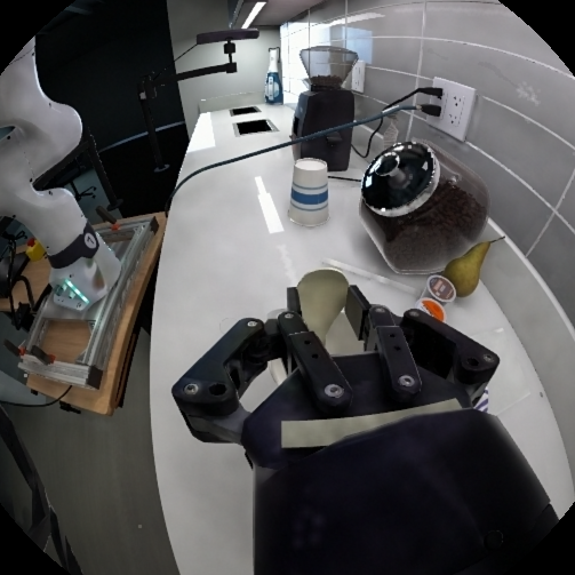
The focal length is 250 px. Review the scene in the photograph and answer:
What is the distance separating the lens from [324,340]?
18.6 centimetres

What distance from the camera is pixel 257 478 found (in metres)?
0.05

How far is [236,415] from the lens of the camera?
0.08 m

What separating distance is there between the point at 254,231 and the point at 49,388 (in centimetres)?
58.5

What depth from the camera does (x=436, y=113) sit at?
0.35 metres

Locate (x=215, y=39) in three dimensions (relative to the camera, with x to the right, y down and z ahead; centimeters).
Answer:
(-19.5, -67.5, 40.5)

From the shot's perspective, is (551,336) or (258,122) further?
(258,122)

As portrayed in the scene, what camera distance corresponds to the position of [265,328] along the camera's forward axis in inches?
4.83

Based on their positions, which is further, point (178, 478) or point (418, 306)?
point (418, 306)

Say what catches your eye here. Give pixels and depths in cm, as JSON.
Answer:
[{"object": "blue cable", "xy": [386, 142], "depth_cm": 41.6}, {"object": "double outlet", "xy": [455, 96], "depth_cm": 29.1}, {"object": "black coffee grinder", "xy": [325, 86], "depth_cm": 43.8}]

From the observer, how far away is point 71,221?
1.040 feet

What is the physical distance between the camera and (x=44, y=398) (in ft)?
3.04

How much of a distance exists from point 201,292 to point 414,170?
359mm

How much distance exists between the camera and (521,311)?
0.28m

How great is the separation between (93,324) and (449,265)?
675mm

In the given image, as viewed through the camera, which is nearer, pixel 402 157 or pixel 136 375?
pixel 402 157

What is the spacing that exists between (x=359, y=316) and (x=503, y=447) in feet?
0.37

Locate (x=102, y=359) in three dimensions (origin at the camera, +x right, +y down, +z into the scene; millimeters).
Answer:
(-357, 138, 367)
